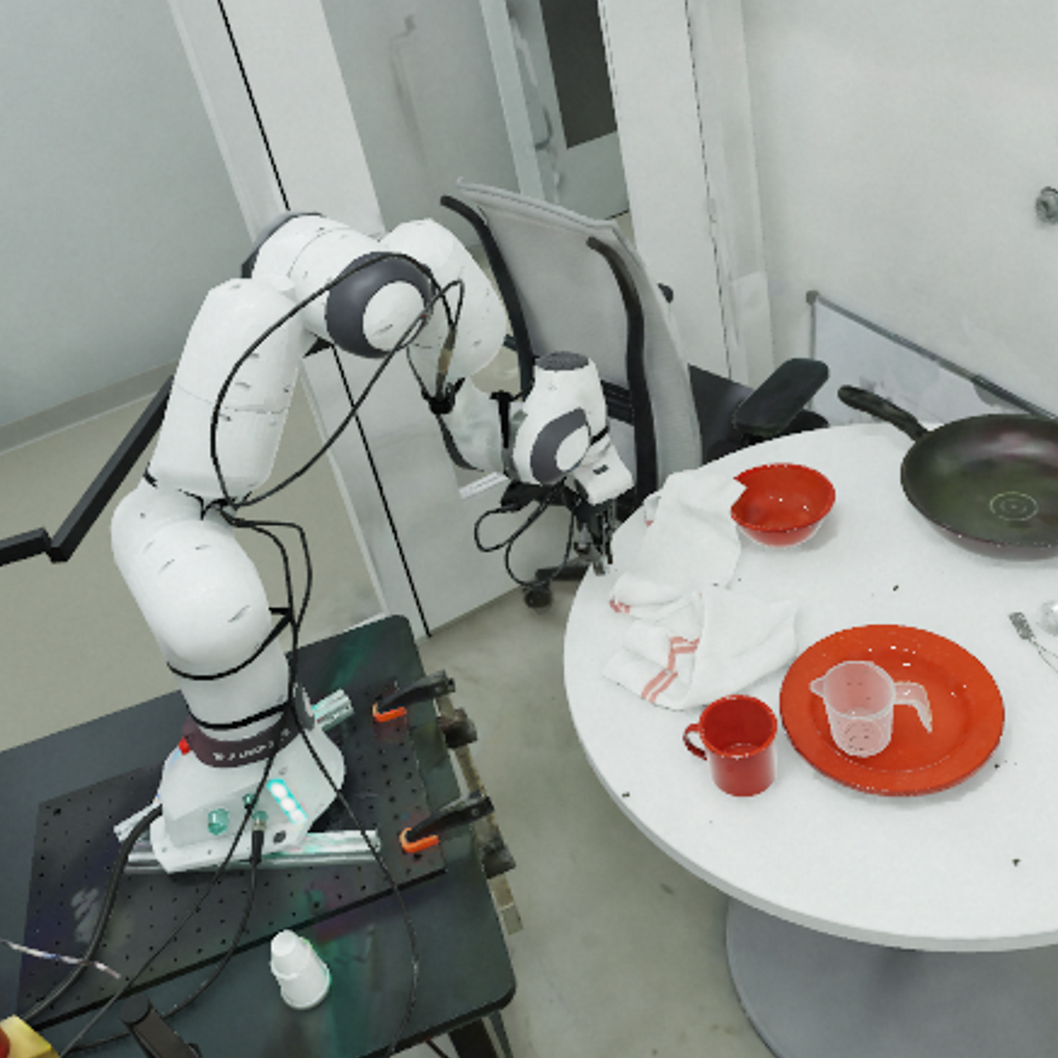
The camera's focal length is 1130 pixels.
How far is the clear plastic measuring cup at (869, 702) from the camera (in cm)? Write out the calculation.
Physical size ≈ 10.9 cm
Edges: (828, 720), (917, 683)
Apparent size = sqrt((917 - 828)^2 + (720 - 683)^2) = 96 px
Distance = focal length * physical size / apparent size = 1130 * 10.9 / 96 = 128.3 cm
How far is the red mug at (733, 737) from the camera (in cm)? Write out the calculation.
Physical size ≈ 11.1 cm
Edges: (704, 708), (774, 778)
Apparent size = sqrt((774 - 704)^2 + (778 - 708)^2) = 99 px
Distance = focal length * physical size / apparent size = 1130 * 11.1 / 99 = 126.7 cm
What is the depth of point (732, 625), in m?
1.50
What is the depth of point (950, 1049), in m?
1.72
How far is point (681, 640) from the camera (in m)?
1.50
